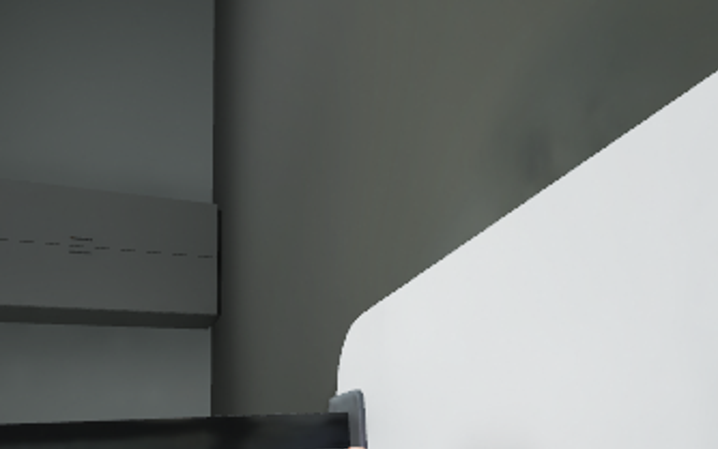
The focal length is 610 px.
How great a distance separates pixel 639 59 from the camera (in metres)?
1.053

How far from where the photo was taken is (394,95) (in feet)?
6.589

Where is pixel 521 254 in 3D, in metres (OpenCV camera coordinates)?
(0.062, 0.012, 0.225)

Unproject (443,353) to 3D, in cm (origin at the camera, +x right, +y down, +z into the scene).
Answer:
(4.0, 5.9, 26.8)

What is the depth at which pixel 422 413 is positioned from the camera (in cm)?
28.0

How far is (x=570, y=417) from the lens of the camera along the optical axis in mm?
189

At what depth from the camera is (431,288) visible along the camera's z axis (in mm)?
286

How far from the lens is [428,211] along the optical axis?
1699 millimetres

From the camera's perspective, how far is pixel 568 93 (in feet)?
3.981

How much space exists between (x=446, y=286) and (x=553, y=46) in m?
1.135

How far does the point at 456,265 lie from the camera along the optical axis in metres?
0.267

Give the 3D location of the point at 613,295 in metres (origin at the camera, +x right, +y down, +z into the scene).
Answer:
(0.078, 0.022, 0.180)

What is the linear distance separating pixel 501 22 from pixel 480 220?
0.455m

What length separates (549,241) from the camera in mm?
211

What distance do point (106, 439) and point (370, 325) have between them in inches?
5.88

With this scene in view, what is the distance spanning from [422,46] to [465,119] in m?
0.386
